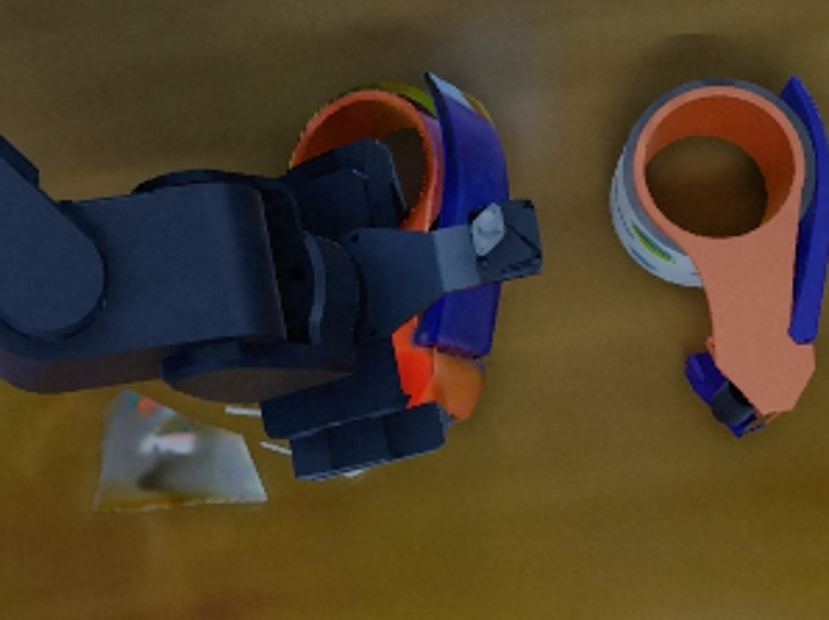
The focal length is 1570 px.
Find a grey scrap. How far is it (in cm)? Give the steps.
Pixel: (143, 460)
Opposite edges: (103, 451), (247, 451)
Apparent size = 247 - 103 = 144 px
Physical size ≈ 7.2 cm
Distance from the camera = focal length * physical size / apparent size = 1570 * 7.2 / 144 = 78.5 cm
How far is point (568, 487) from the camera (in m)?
0.761
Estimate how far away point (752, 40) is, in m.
0.779
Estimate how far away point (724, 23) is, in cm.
78.1
